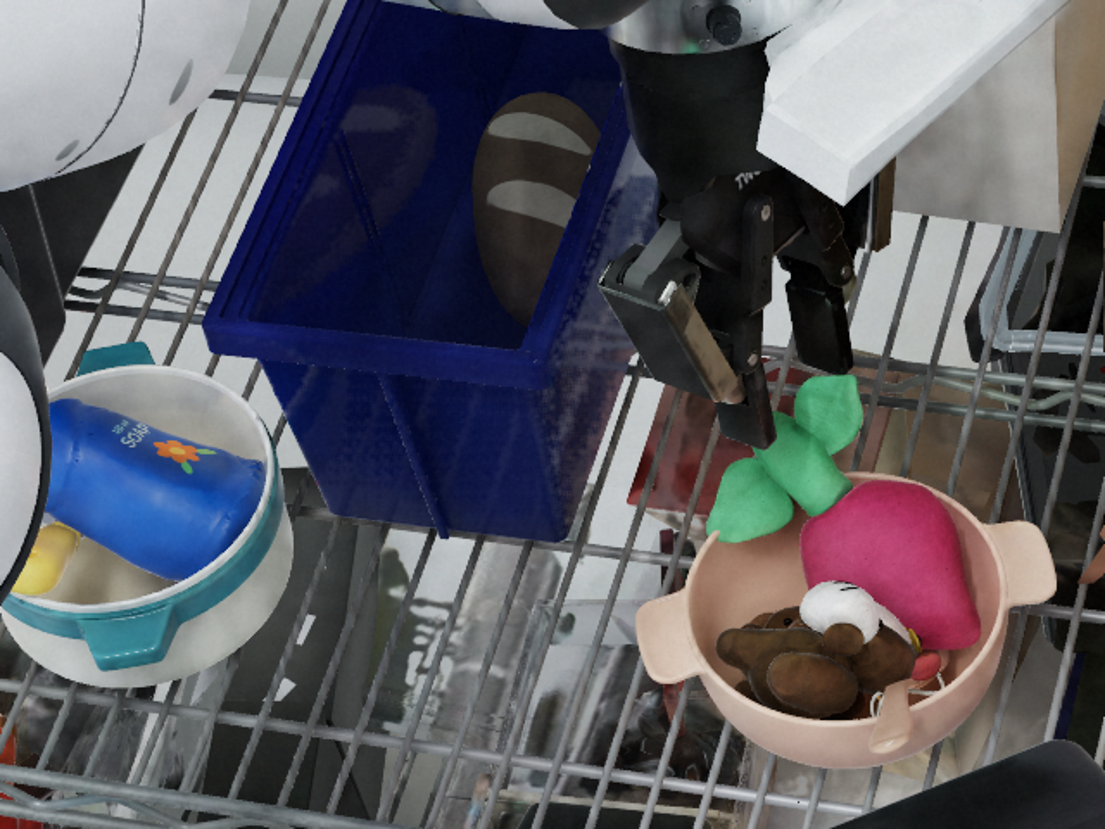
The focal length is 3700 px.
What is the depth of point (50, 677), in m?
2.060
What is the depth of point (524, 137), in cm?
154.0
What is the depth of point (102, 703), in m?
1.454
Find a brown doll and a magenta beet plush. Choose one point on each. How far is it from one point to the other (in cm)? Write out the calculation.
Brown doll: at (864, 664), depth ~ 134.2 cm
Magenta beet plush: at (907, 541), depth ~ 136.7 cm
Offset across the image ~ 4.7 cm
Depth offset = 136.7 - 134.2 = 2.5 cm
Straight-line distance = sqrt(offset across the image**2 + depth offset**2) = sqrt(4.7**2 + 2.5**2) = 5.3 cm
